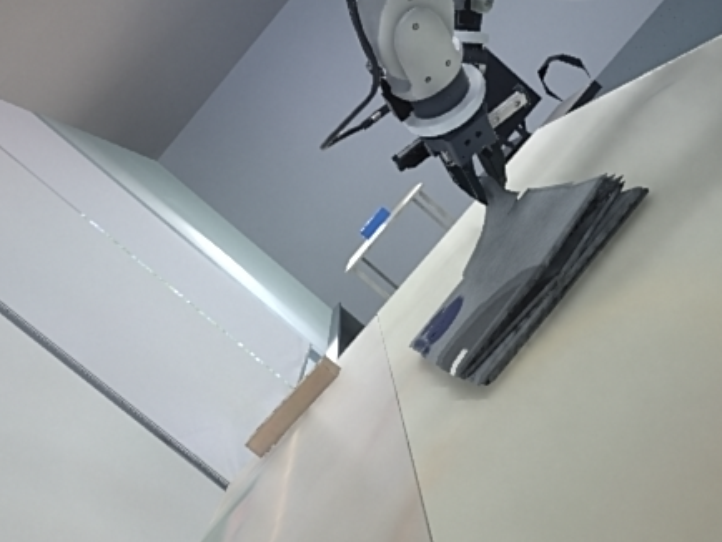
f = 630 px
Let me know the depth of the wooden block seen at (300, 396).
approx. 0.925 meters
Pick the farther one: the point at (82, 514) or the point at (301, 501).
the point at (82, 514)
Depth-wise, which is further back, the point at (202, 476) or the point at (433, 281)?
the point at (202, 476)
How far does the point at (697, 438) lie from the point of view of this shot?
approx. 0.195 meters
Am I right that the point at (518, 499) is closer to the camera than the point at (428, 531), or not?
yes
